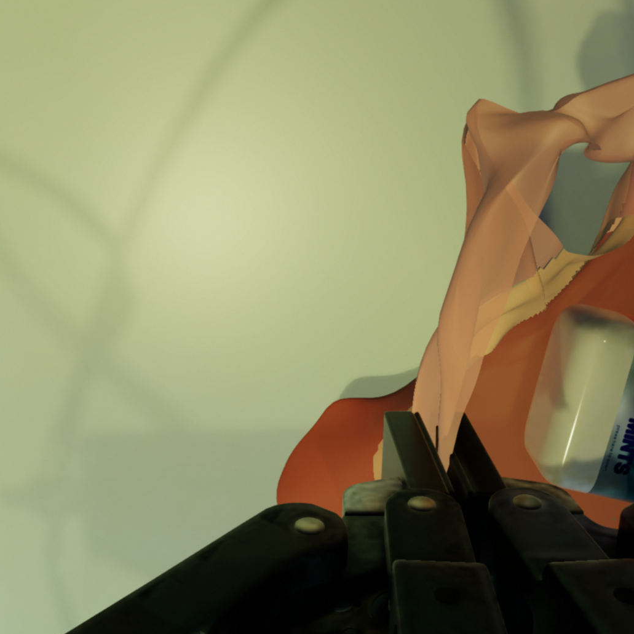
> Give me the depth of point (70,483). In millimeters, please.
about 333 millimeters
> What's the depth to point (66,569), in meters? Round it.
about 0.35 meters
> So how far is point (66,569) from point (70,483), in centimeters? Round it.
about 4 centimeters
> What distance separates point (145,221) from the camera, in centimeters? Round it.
about 30 centimeters
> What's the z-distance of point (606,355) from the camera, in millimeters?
about 240 millimeters
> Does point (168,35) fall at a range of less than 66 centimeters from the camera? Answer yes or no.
yes
